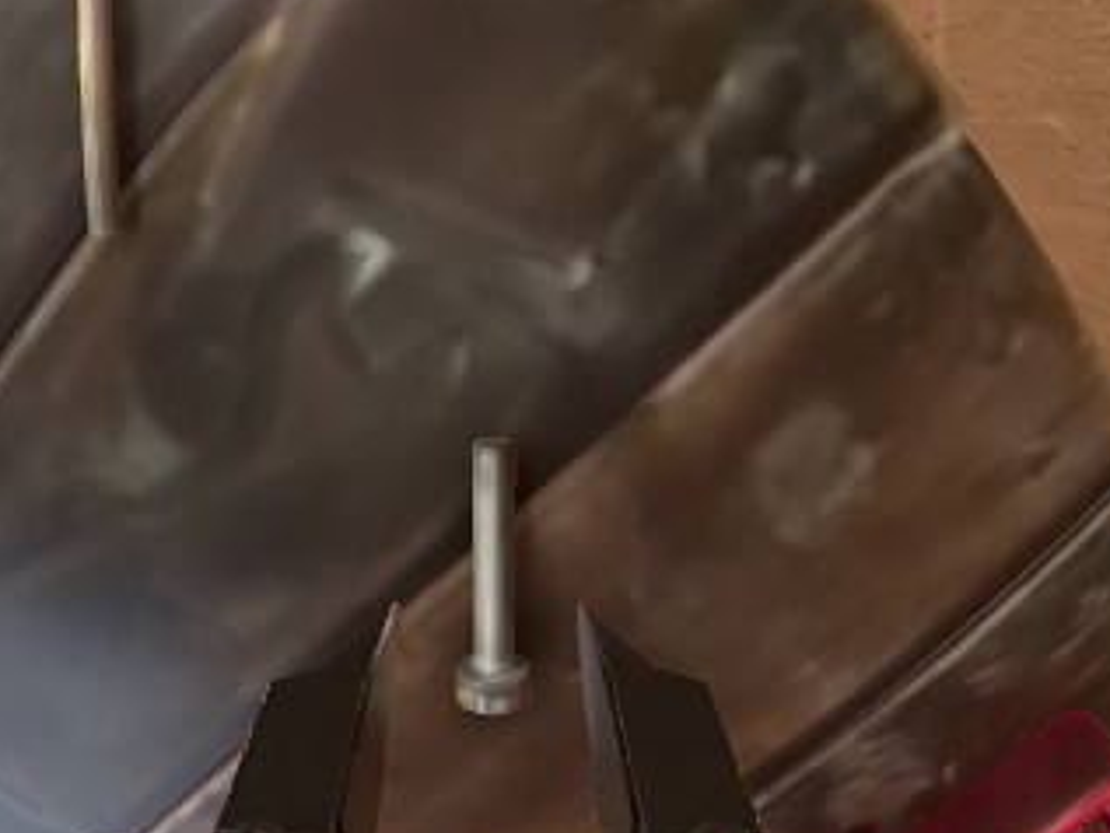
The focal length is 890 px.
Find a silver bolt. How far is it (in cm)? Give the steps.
Location: (502, 680)
Edge pixels: (493, 437), (493, 714)
Apparent span = 714 - 437 = 277 px
Real span ~ 4.4 cm
Depth = focal length * real span / apparent span = 890 * 4.4 / 277 = 14.1 cm
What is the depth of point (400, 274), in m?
0.124
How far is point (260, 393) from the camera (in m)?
0.131
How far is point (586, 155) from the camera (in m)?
0.118
